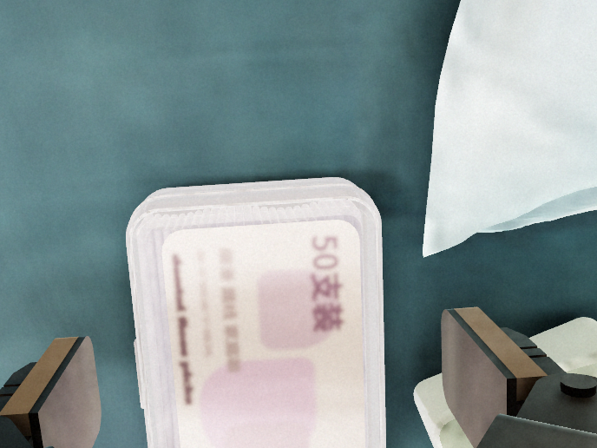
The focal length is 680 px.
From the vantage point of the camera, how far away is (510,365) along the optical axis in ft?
0.383

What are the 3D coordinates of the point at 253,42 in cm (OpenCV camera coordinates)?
(-1.1, -4.4, 16.5)

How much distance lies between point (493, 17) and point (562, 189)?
3.7 centimetres

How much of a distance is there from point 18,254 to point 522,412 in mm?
128

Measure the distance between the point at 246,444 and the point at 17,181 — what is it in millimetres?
86

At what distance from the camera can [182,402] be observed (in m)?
0.156

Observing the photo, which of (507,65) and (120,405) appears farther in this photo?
(120,405)

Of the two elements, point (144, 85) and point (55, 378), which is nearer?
point (55, 378)

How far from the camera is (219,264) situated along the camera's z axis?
15.0cm

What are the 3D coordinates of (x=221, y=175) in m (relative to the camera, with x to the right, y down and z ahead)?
(-0.019, -0.012, 0.171)

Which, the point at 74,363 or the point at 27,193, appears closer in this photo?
the point at 74,363

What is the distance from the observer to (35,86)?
0.533 ft

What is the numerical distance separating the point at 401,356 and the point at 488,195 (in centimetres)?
5.9

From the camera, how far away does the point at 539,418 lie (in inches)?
3.84

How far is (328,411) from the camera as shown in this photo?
16.0 centimetres

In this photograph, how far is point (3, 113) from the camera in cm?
16.3

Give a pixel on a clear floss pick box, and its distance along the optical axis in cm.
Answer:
(249,264), 15.0 cm

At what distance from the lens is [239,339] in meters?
0.154
